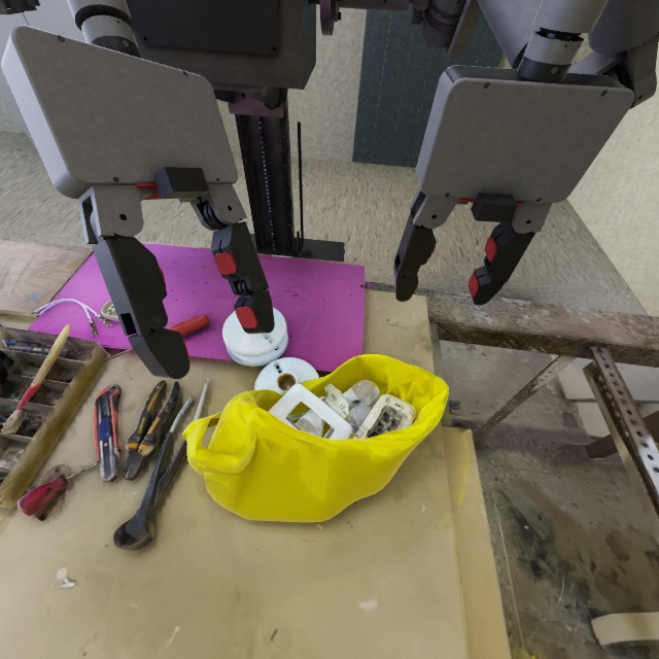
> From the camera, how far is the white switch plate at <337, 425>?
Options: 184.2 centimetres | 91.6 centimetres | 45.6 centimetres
45.6 centimetres
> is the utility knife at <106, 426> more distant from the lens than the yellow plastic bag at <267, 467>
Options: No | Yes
Yes
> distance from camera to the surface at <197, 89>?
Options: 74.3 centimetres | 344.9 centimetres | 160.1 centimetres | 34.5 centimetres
34.5 centimetres
